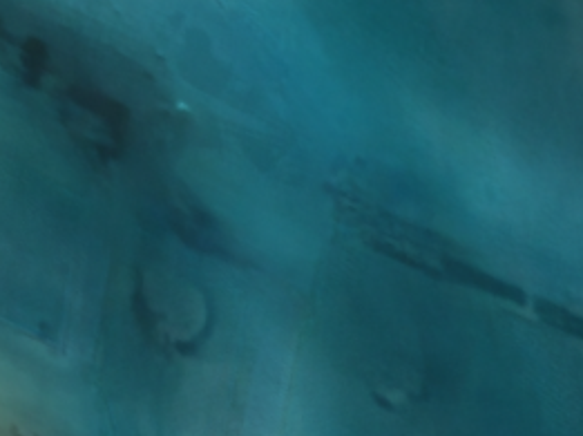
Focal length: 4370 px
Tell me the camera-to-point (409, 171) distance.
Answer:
Around 1.96 meters.
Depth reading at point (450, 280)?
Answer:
Around 1.99 meters.
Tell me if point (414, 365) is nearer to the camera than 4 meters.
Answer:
Yep.
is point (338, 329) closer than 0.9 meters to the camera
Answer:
Nope.
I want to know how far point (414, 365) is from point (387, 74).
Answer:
Around 0.16 meters.
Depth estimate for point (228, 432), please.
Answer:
Around 2.12 meters.
